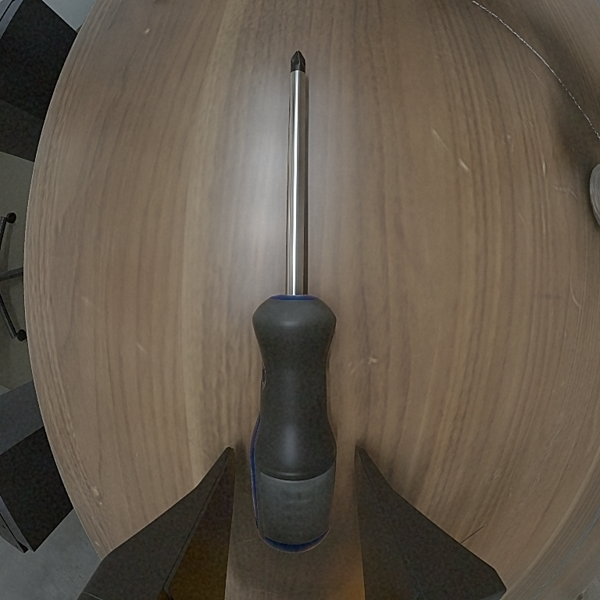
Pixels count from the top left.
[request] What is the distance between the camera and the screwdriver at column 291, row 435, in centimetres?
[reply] 9.1
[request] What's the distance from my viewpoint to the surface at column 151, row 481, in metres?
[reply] 0.128
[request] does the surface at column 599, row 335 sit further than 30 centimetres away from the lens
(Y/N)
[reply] N.
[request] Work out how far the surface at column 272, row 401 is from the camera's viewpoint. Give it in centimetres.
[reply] 9.3
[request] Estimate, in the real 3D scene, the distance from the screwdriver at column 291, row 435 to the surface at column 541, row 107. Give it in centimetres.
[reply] 20.3
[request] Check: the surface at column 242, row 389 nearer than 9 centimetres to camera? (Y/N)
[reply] N.
